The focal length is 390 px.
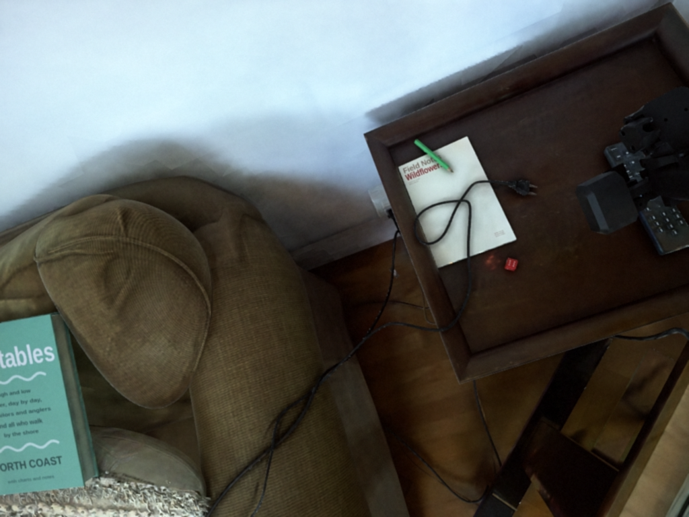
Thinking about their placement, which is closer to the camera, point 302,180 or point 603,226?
point 603,226

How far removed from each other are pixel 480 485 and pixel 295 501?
78.3 cm

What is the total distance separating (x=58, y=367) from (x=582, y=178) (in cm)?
78.8

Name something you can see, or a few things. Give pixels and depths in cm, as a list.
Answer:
- white book [418,180]: 64.8 cm
- black cable [517,185]: 59.3 cm

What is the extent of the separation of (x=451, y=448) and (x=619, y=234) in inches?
32.79

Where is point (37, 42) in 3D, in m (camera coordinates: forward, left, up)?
(0.424, 0.333, 0.235)

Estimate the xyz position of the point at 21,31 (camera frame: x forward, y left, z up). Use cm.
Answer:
(41.1, 33.9, 23.8)

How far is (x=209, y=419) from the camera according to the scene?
1.940 ft

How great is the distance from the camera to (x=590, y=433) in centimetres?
106.8

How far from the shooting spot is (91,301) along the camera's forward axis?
50.8cm

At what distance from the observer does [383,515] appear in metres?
0.859

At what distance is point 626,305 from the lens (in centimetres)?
53.1

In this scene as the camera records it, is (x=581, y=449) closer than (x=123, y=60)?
No

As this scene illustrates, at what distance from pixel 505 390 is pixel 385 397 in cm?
35.4

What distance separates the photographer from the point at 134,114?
553 mm

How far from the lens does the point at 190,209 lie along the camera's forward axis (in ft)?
2.058

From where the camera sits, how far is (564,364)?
1.014 metres

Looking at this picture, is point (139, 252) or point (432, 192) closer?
point (139, 252)
